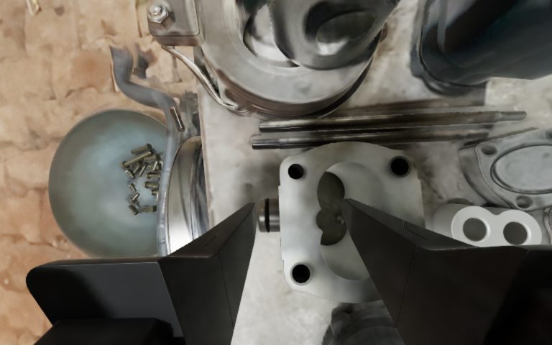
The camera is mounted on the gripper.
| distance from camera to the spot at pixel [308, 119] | 0.184 m |
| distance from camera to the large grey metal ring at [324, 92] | 0.159 m |
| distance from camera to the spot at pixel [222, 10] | 0.161 m |
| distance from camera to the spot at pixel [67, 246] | 0.590 m |
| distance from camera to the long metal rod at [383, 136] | 0.178 m |
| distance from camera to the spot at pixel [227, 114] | 0.195 m |
